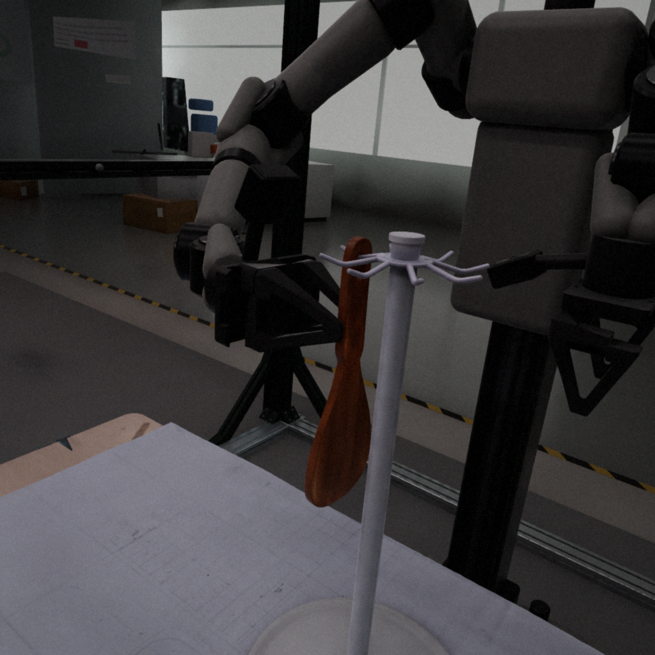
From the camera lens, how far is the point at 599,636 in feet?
4.705

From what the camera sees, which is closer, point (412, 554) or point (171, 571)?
point (171, 571)

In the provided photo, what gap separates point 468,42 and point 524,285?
344 mm

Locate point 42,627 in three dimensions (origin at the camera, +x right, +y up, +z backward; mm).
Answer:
(-285, -300, -573)

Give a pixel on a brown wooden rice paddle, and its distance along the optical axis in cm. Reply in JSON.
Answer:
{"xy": [345, 418], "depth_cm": 45.3}

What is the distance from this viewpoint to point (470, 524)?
1.104 m

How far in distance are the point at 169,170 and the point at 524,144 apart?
42.83 inches

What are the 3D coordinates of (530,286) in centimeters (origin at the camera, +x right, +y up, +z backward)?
(28.4, 5.8, -80.2)

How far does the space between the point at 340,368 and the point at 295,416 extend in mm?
1866

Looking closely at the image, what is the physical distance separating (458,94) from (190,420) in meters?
1.756

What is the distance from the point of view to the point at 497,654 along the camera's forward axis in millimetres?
587

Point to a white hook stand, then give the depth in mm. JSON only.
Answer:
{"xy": [388, 627], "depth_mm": 595}

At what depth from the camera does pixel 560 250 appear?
2.519 feet

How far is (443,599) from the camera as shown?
2.128 feet

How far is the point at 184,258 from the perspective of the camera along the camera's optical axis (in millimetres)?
598

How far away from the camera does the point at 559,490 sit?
2028mm

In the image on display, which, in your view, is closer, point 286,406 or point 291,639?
point 291,639

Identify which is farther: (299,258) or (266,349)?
(299,258)

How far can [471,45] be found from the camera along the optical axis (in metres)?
0.771
